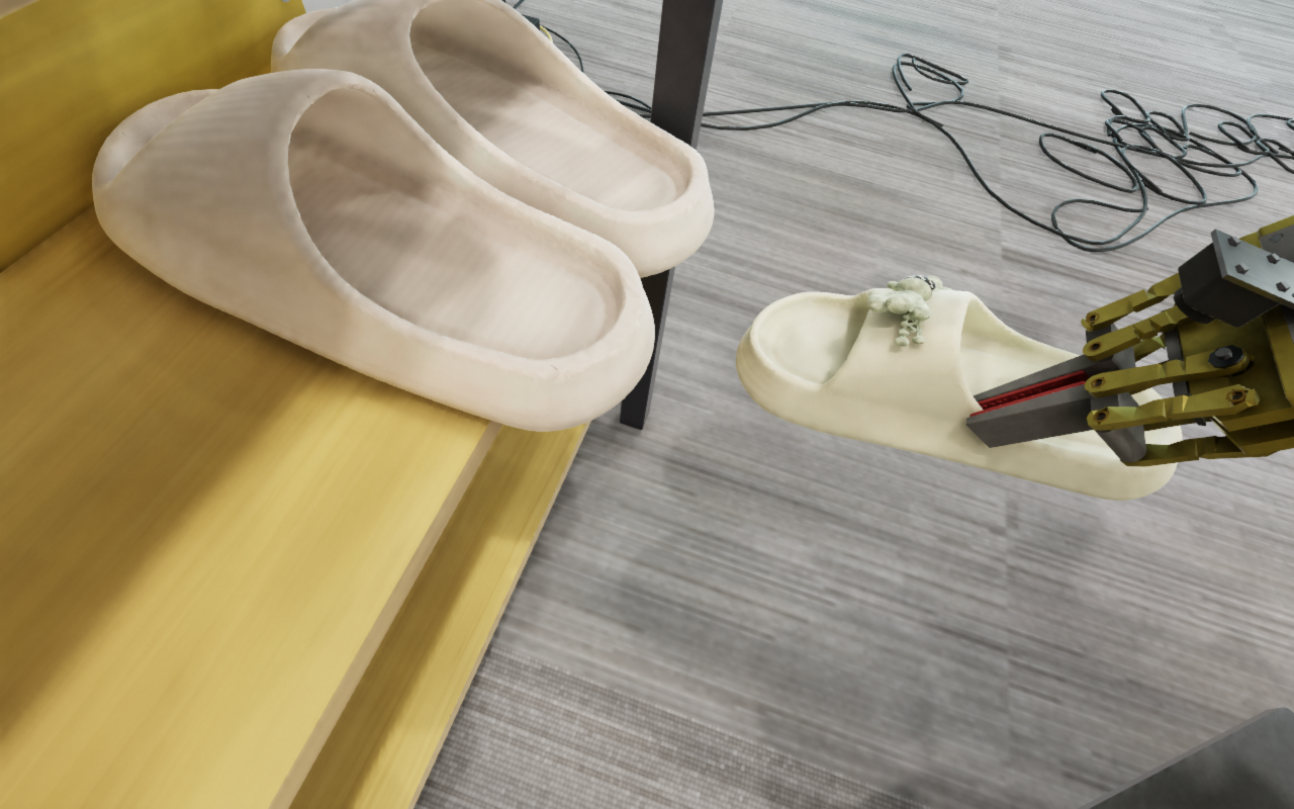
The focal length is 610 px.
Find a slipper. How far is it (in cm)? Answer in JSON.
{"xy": [403, 229], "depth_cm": 28.3}
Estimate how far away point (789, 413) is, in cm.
36.6
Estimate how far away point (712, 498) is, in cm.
59.1
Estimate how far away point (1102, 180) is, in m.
0.96
